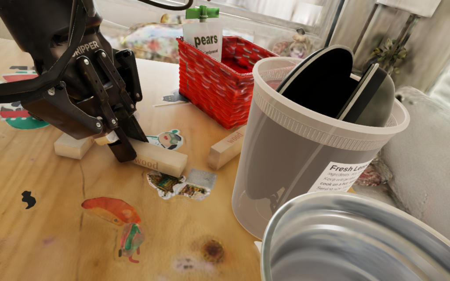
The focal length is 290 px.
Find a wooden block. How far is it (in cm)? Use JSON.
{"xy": [166, 164], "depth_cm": 29.3}
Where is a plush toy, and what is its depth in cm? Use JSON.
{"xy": [295, 49], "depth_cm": 162.3}
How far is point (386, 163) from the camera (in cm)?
133.7
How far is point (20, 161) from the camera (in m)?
0.273
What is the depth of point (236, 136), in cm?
34.2
